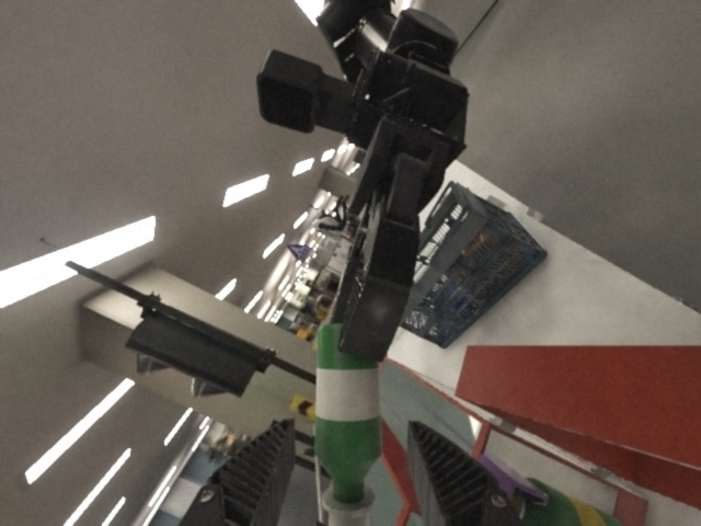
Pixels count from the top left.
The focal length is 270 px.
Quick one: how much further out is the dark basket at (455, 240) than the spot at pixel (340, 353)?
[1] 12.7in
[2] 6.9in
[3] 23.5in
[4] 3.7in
[1] 12.7in
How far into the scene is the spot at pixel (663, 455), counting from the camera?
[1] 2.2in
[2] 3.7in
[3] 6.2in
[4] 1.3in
[2] 3.7in
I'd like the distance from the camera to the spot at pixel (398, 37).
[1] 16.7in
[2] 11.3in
[2] 11.3in
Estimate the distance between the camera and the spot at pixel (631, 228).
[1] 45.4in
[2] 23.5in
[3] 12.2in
[1] 45.4in
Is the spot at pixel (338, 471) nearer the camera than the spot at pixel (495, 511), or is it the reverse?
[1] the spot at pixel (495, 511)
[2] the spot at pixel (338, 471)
[1] the spot at pixel (495, 511)
